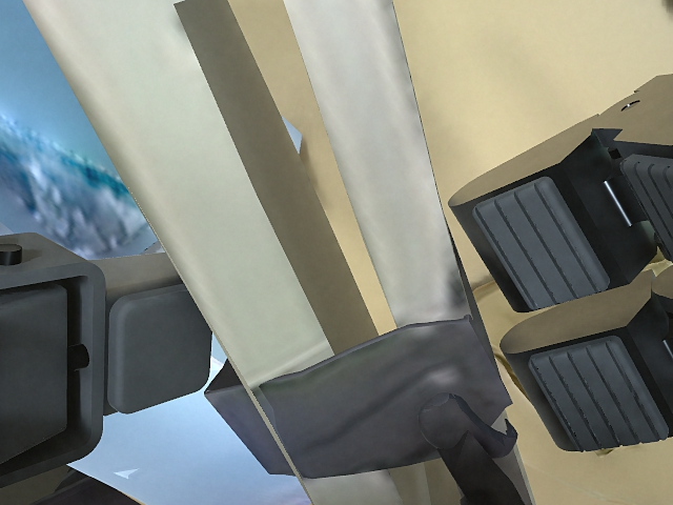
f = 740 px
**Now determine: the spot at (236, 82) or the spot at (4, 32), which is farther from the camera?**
spot at (4, 32)

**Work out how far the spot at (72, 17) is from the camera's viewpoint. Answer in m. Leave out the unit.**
0.089

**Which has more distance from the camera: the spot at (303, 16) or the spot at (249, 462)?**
spot at (249, 462)

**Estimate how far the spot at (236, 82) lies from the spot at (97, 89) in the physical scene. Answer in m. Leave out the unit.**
0.027

